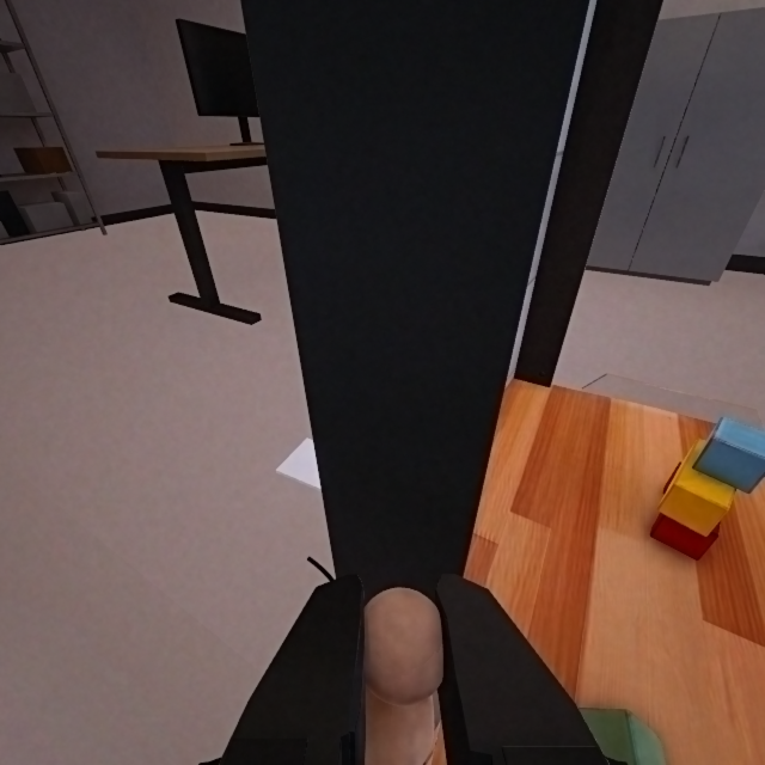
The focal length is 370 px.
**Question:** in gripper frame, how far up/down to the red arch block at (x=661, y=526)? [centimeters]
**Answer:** down: 7.3

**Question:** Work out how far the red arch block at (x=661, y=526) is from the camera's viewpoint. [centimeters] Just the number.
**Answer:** 25.8

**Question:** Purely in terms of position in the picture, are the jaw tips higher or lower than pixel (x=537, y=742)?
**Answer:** Higher.

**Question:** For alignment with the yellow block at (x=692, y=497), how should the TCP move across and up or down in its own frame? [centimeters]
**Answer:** right: 18.9 and down: 4.0

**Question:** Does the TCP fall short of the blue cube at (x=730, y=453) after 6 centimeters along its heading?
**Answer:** Yes.

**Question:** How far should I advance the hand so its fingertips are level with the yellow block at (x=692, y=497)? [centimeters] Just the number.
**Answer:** 13.9

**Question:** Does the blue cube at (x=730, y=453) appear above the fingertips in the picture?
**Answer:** Yes.

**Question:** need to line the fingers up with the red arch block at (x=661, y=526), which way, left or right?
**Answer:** right

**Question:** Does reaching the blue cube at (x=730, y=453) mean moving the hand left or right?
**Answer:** right

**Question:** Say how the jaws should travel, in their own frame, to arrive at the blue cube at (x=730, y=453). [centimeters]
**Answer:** right: 20.7, down: 1.1 and forward: 13.8

